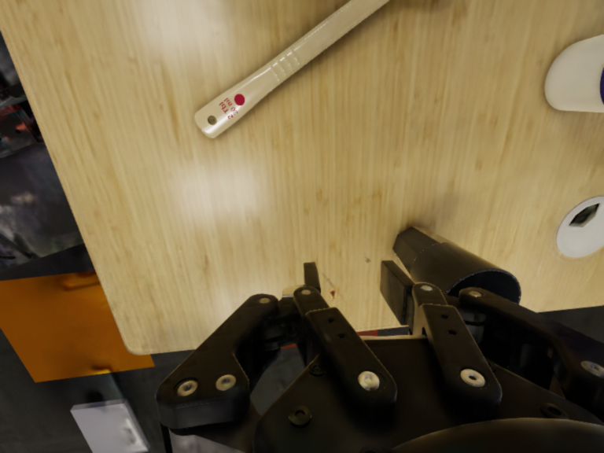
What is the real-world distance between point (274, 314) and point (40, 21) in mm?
335

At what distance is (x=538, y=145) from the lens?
0.327 meters

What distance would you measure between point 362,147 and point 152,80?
0.743ft

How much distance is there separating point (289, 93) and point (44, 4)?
0.223 metres

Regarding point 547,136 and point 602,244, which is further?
point 602,244

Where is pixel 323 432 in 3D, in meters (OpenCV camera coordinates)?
(0.005, 0.046, 0.061)

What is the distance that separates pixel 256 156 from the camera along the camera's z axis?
30.0cm

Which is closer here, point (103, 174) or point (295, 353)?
point (103, 174)

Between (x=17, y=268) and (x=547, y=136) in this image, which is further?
(x=17, y=268)

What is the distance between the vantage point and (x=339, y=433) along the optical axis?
0.060 meters

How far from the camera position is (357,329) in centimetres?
41.0

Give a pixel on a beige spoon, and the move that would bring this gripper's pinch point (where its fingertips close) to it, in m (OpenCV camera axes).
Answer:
[222,113], offset (-0.108, -0.144, 0.103)

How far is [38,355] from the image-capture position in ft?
4.445

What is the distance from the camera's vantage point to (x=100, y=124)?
274mm

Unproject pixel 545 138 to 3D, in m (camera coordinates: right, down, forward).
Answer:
(0.292, -0.105, 0.324)

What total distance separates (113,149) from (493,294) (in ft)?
1.131

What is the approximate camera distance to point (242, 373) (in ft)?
0.246

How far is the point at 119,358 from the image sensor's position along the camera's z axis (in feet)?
4.615
